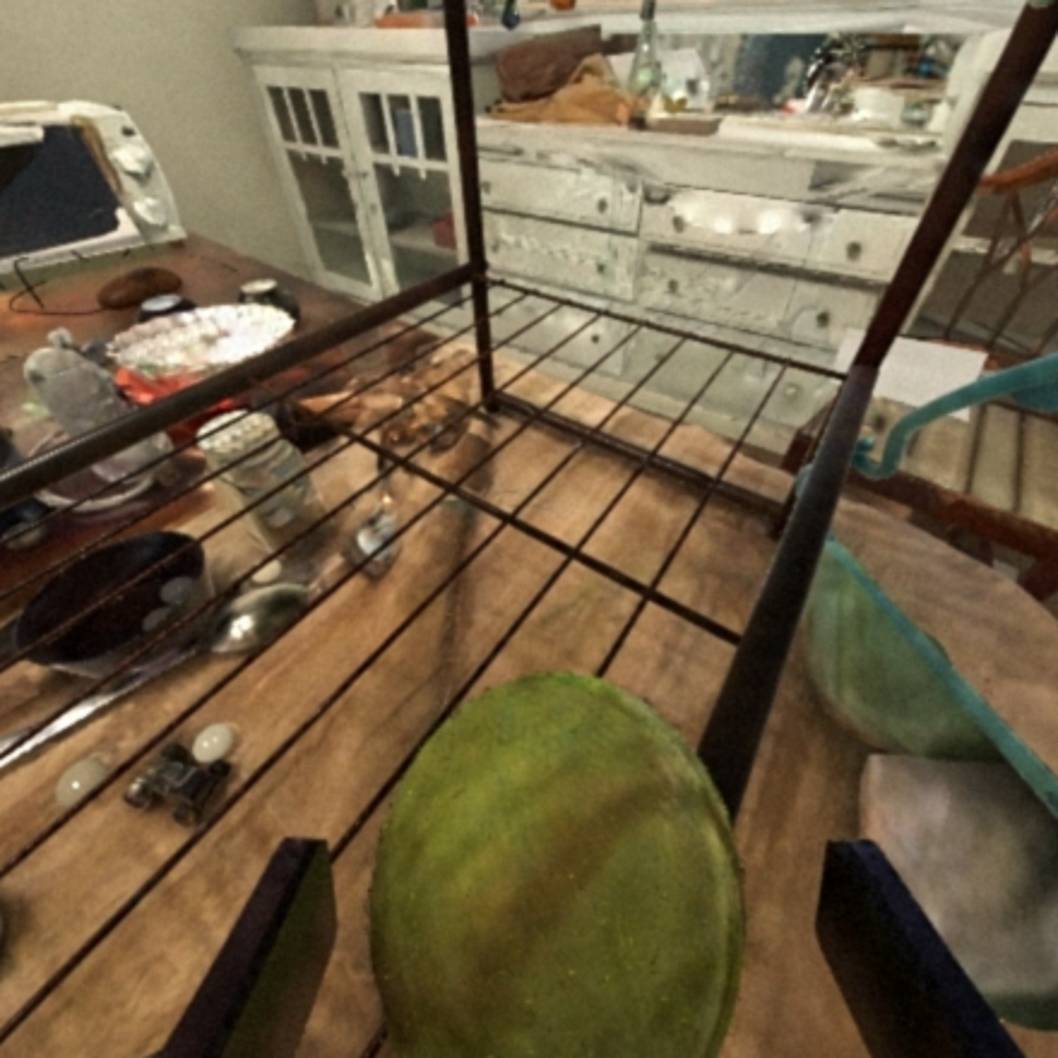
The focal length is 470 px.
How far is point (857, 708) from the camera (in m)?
0.23
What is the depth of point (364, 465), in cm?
41.8
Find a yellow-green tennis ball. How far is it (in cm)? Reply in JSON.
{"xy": [599, 881], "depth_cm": 6.1}
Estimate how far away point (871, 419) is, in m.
1.03
